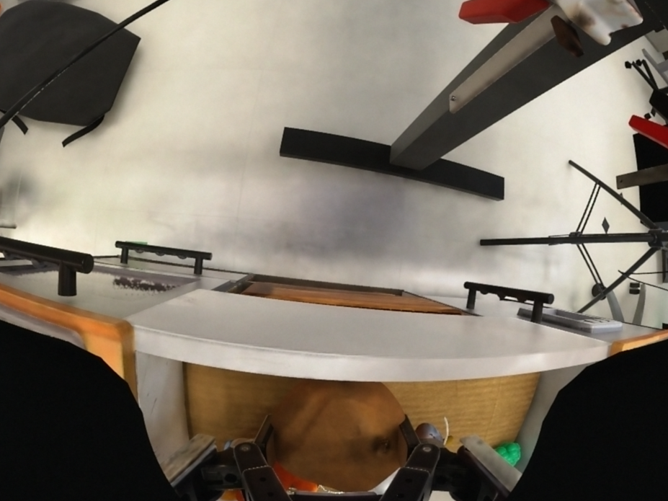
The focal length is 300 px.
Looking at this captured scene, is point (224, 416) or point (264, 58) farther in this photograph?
point (264, 58)

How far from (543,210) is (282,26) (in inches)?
38.63

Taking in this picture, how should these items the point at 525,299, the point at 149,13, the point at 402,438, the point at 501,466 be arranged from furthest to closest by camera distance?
the point at 149,13 → the point at 525,299 → the point at 402,438 → the point at 501,466

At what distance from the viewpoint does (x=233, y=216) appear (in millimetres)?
660

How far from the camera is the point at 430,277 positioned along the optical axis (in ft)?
2.39

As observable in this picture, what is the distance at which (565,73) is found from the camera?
0.729ft

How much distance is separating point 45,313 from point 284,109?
2.283ft

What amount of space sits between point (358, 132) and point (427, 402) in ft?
2.12

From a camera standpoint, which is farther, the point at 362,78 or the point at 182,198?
the point at 362,78

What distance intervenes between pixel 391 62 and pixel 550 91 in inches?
26.80

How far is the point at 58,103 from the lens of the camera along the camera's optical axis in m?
0.50

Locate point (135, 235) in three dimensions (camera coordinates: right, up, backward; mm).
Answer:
(-493, 39, -622)

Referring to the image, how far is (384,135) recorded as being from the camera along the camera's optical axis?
0.71 m

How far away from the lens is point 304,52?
0.68 m

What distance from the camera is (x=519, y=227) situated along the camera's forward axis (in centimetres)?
77.6

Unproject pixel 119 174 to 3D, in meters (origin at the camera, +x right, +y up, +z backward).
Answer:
(-0.557, 0.197, -0.614)

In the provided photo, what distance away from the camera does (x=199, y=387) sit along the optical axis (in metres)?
0.18
